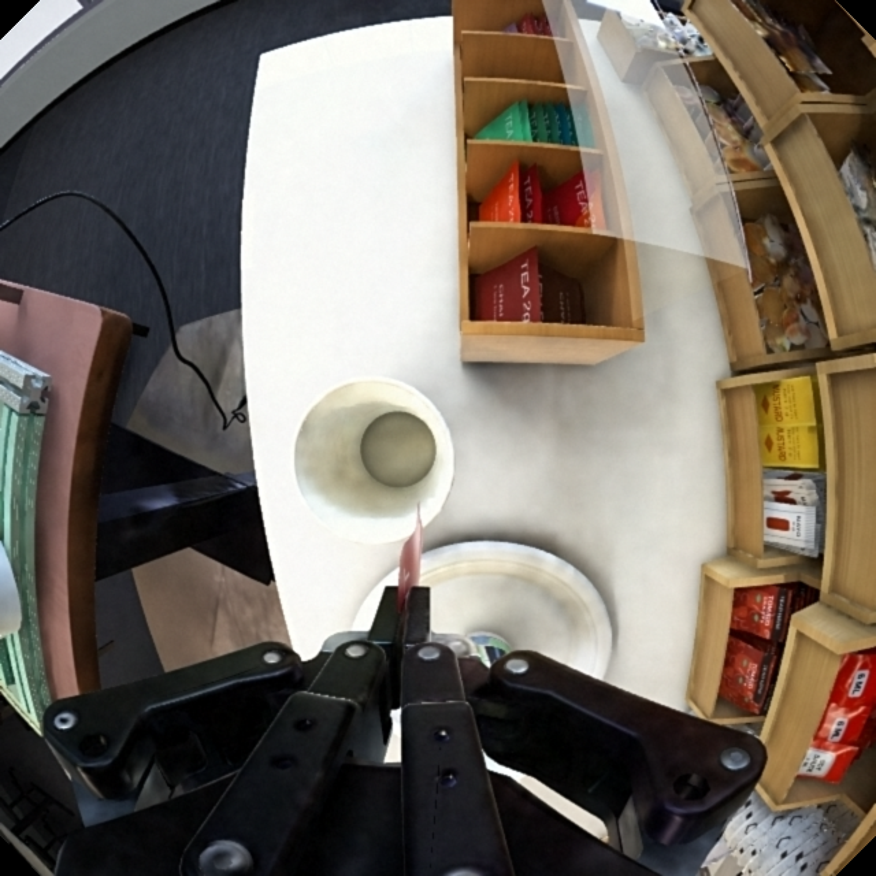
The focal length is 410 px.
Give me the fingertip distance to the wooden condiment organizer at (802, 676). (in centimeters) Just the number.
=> 27.9
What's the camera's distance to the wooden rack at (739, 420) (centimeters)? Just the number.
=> 28.3
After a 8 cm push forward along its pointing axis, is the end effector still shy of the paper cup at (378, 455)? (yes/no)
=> Yes
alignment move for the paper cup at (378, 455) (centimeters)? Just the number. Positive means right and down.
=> (-3.7, -3.3)
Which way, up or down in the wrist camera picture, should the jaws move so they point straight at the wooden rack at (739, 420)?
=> up
